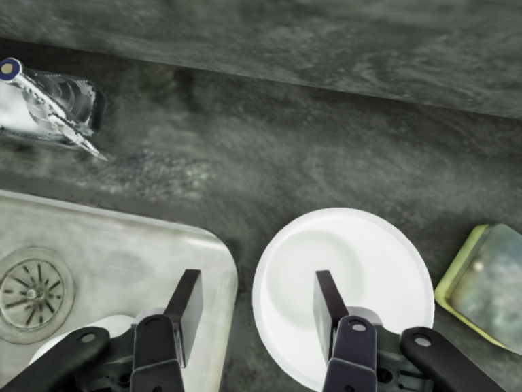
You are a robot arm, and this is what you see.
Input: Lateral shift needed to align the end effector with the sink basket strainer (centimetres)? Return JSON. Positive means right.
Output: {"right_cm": -28.4}
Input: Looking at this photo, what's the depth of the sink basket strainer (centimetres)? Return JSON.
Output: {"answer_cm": 38.1}
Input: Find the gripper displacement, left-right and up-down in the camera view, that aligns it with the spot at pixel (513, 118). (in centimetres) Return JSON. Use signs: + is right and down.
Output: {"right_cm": 19.8, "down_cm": -8.0}
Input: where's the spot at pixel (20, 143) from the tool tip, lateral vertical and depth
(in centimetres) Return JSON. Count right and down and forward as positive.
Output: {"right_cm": -19.1, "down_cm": -6.1, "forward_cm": 11.0}
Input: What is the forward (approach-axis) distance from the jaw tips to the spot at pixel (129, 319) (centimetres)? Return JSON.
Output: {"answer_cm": 16.4}
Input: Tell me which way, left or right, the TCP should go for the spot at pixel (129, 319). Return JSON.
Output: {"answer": "left"}
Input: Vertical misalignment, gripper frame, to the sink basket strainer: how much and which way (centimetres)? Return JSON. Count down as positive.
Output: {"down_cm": 14.2}
